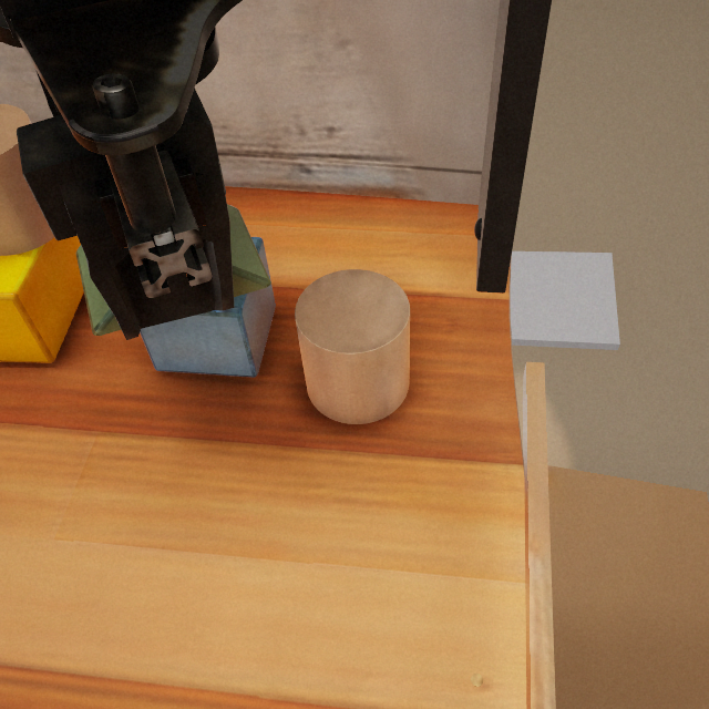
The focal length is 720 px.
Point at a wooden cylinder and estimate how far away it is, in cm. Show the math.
Position in the image: (374, 317)
Edges: (352, 269), (352, 424)
Apparent span = 424 − 269 = 155 px
Physical span ≈ 4.1 cm
Depth = focal length × physical span / apparent span = 720 × 4.1 / 155 = 19.0 cm
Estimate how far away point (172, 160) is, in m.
0.113
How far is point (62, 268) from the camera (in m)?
0.217
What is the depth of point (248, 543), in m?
0.175
